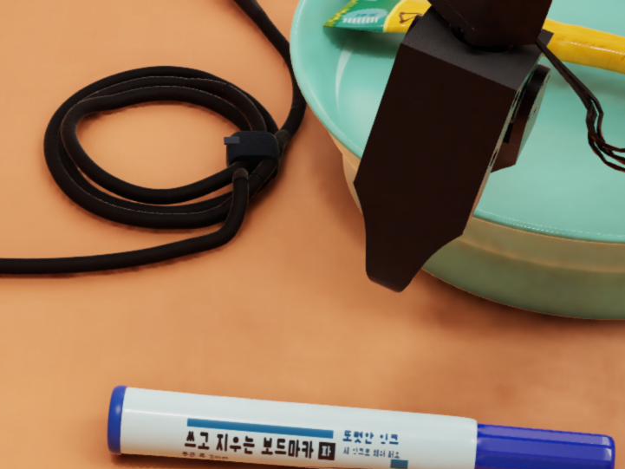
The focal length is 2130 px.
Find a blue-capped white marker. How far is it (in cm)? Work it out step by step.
Position in the image: (452, 440)
Edges: (107, 419), (476, 446)
Span in pixels = √((476 - 107)² + (446 - 419)²) = 370 px
Actual span ≈ 9.7 cm
Distance = focal length × actual span / span in pixels = 2130 × 9.7 / 370 = 55.8 cm
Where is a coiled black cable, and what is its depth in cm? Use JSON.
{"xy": [153, 84], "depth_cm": 70.3}
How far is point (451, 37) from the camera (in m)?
0.509
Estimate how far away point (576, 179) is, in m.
0.628
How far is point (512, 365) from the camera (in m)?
0.604
